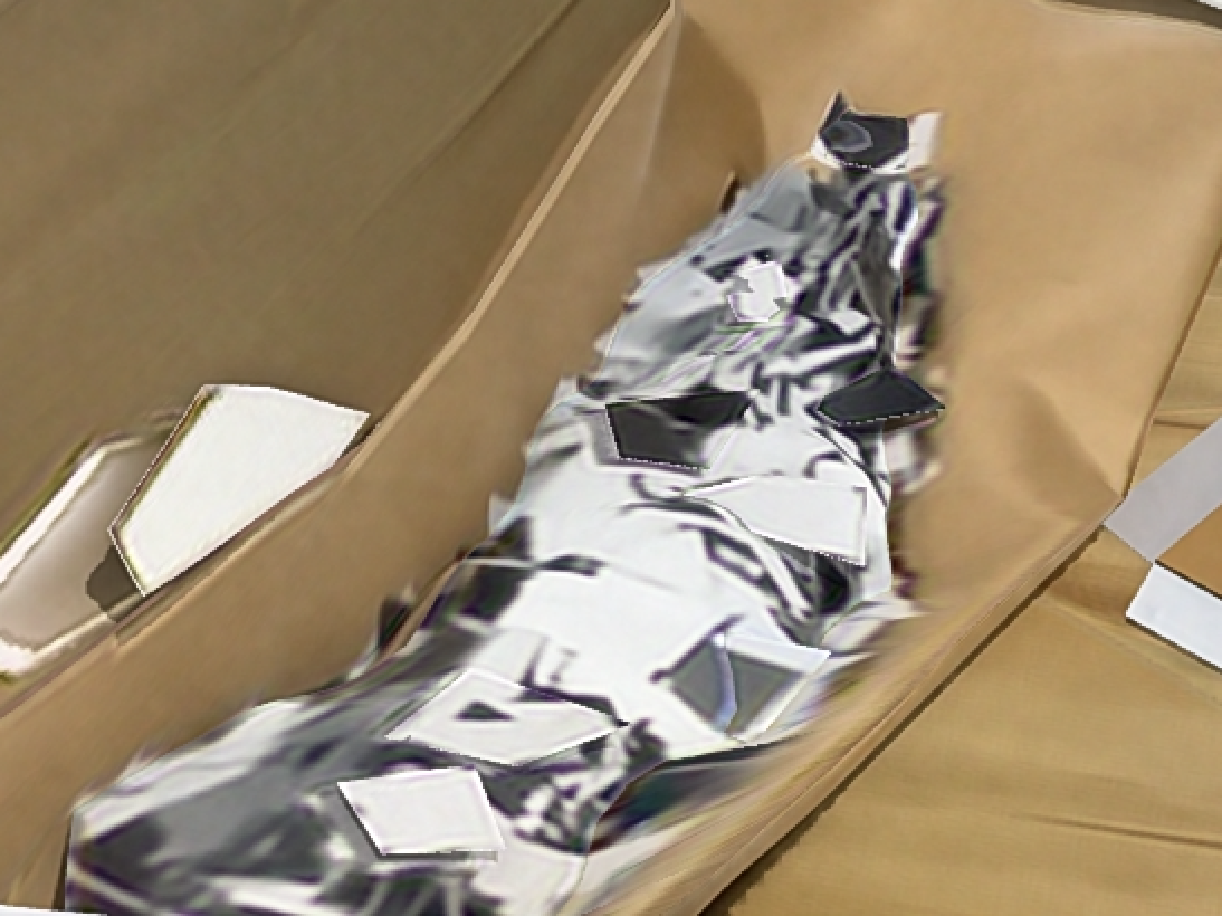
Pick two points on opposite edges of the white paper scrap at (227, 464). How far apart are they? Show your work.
True span ≈ 3.0 cm
Opposite edges: (187, 408), (262, 513)
Apparent span = √((262 − 187)² + (513 − 408)²) = 129 px
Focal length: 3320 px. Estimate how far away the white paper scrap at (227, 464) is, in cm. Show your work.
Distance = focal length × true span / apparent span = 3320 × 3.0 / 129 = 77.2 cm
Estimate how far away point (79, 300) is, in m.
0.81
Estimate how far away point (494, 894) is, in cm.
77.6
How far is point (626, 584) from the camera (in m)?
0.85
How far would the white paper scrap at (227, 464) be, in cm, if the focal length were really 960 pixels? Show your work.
Distance = focal length × true span / apparent span = 960 × 3.0 / 129 = 22.3 cm
